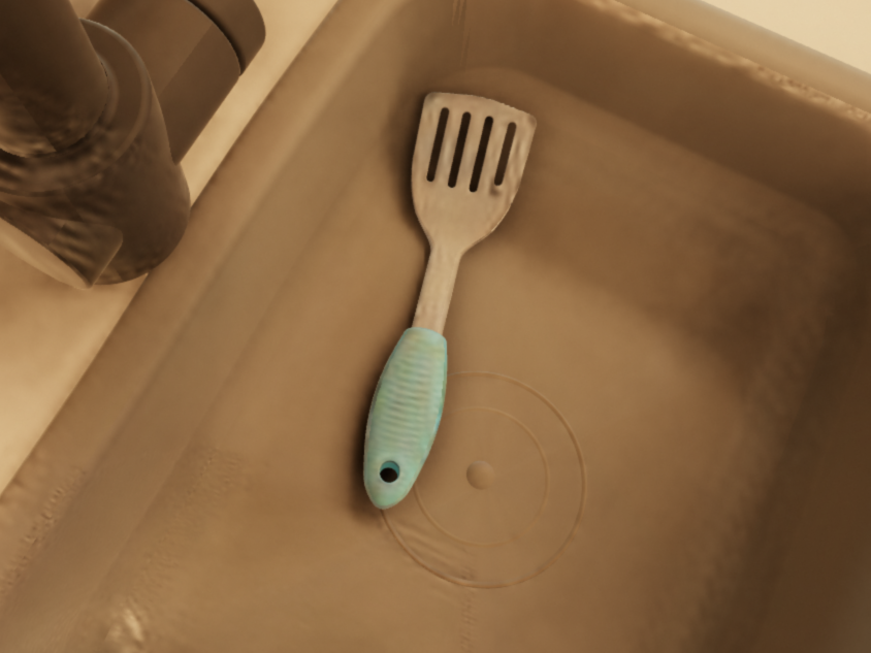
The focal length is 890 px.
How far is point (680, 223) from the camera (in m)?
0.28
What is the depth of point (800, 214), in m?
0.27
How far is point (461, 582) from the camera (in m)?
0.24
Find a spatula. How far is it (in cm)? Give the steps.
Location: (446, 219)
Opposite edges: (371, 502), (484, 98)
Size in pixels = sqrt((484 - 371)^2 + (502 - 98)^2) = 420 px
Physical size ≈ 12.5 cm
Distance from the camera = focal length * physical size / size in pixels = 890 * 12.5 / 420 = 26.5 cm
